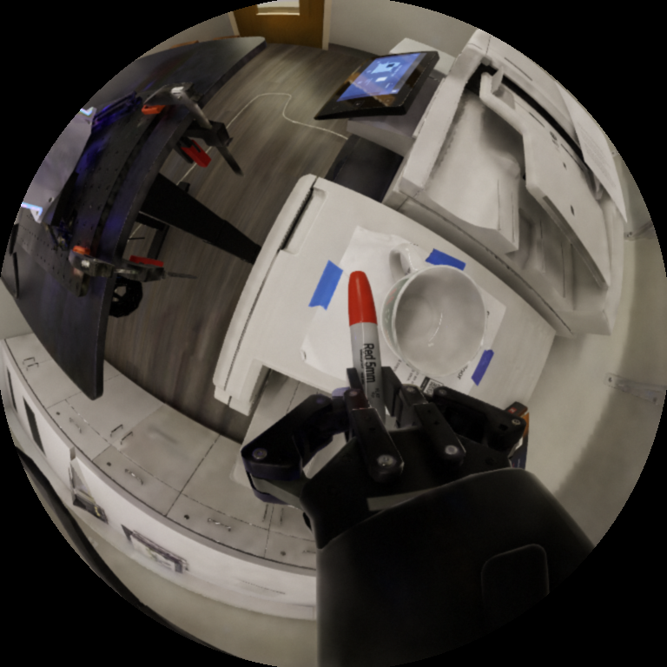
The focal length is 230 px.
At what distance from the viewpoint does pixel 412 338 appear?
0.31 m

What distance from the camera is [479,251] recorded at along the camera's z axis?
0.30 metres

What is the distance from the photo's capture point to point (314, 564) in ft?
2.19

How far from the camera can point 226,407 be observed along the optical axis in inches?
52.94

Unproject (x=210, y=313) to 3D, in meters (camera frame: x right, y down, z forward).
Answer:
(-0.735, -0.117, 1.259)

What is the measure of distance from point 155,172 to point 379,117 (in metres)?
0.36

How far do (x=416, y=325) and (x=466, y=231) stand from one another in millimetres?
160

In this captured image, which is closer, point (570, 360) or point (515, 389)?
point (515, 389)

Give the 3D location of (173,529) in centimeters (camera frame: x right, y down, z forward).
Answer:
(-64.6, 79.0, 53.8)

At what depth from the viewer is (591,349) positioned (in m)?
0.33

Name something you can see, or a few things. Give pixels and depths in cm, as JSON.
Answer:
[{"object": "cabinet door", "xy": [167, 439], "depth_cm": 98.5}, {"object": "copier", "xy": [507, 165], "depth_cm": 24.3}, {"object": "drawer", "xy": [141, 488], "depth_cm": 61.4}]

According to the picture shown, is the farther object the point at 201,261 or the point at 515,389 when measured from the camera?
the point at 201,261

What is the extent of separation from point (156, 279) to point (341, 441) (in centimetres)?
40.7

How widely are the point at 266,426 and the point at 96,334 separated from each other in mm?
311

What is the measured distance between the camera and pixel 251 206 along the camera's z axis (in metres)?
1.18

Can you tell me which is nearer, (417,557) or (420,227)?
(417,557)

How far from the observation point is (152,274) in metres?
0.23

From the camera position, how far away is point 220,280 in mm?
1235
